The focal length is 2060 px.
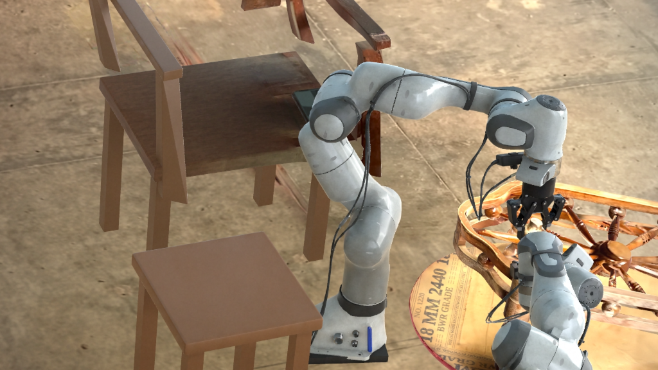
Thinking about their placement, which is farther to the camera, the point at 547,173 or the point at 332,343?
the point at 332,343

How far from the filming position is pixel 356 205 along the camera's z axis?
4881 millimetres

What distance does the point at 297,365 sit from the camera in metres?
4.499

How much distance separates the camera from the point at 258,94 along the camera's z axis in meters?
5.168

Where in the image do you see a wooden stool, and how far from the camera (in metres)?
(198, 297), 4.443 metres

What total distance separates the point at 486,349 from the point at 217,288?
0.865m

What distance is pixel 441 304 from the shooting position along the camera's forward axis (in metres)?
5.183

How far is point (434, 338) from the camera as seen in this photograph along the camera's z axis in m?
5.059

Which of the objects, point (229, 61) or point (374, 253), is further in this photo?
point (229, 61)

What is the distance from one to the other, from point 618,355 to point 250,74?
115.9cm

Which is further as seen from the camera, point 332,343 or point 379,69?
point 332,343

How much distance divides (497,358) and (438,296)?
3.519ft

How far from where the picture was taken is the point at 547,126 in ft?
15.130

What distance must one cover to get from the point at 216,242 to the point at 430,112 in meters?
0.567

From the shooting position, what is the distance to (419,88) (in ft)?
15.215

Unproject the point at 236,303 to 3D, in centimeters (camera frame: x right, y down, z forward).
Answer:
(-20.0, 25.5, 443.8)

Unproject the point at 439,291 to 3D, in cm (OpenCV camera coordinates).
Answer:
(27.9, 26.9, 523.2)

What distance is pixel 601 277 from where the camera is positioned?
17.619 ft
